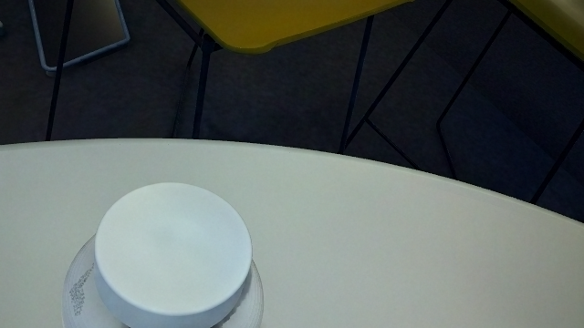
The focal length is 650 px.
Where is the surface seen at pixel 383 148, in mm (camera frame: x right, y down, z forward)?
(270, -47, 1910)

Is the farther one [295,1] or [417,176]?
[295,1]

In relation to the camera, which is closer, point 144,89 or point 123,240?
point 123,240

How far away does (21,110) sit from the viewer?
1.644 metres

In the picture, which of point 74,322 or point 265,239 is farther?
point 265,239

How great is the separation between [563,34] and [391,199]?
98.4 centimetres

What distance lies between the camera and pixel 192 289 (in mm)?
156

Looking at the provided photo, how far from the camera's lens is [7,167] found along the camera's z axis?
0.279 m

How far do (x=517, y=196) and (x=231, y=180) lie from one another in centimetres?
177.3

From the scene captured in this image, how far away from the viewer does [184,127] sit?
5.757ft

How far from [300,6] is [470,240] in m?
0.750

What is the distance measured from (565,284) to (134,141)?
0.216m

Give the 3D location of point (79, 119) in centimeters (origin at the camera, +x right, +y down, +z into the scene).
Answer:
(-54.8, -11.4, 167.5)

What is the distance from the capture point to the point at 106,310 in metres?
0.167

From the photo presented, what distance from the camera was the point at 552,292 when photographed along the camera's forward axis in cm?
30.6

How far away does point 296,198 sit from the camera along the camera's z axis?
30.6cm

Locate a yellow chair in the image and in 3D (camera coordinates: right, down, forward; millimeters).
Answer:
[548, 17], at (472, -269, 1193)

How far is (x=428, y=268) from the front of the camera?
29.8 cm
